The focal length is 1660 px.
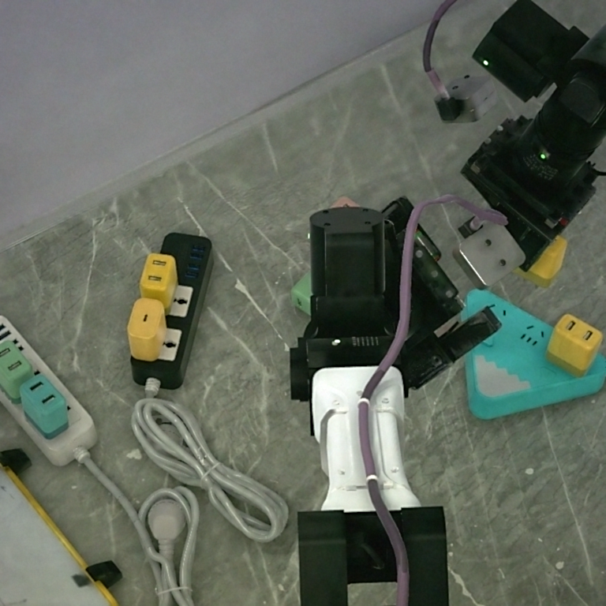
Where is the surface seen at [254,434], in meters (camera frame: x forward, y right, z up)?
(1.548, -0.045, -0.122)

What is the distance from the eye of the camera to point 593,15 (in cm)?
182.7

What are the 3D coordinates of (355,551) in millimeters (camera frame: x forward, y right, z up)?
(1001, 32, -150)

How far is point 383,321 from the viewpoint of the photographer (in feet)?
4.051

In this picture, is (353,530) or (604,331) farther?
(604,331)

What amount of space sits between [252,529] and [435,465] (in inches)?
7.32

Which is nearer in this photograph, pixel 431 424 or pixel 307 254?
pixel 431 424

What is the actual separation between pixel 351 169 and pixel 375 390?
0.605m

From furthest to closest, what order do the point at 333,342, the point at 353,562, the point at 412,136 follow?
the point at 412,136 → the point at 333,342 → the point at 353,562

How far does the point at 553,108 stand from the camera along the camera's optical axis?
135.6 cm

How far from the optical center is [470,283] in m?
1.637

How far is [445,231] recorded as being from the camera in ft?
5.483

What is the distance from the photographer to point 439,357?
136.7cm

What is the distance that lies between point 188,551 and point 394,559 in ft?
1.489

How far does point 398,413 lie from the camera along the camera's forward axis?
1124 mm

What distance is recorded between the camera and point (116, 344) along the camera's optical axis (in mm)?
1602

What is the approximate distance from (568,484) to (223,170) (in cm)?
48.6
